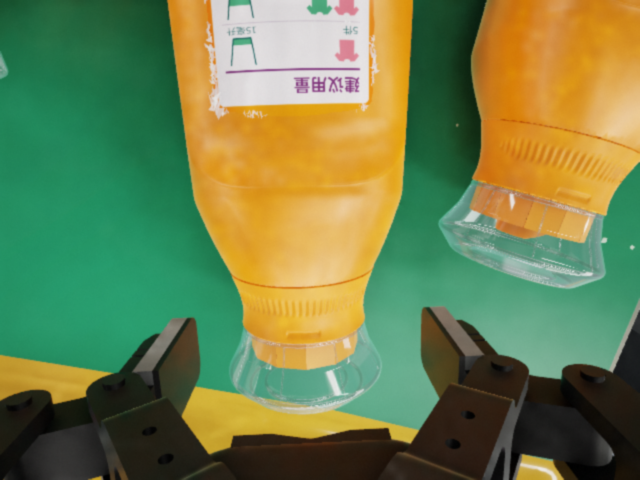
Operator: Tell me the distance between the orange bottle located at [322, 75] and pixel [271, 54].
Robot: approximately 17 millimetres
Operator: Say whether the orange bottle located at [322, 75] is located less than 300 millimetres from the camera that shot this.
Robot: yep
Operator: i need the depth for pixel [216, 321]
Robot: approximately 217 millimetres
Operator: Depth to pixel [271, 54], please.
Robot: approximately 133 millimetres
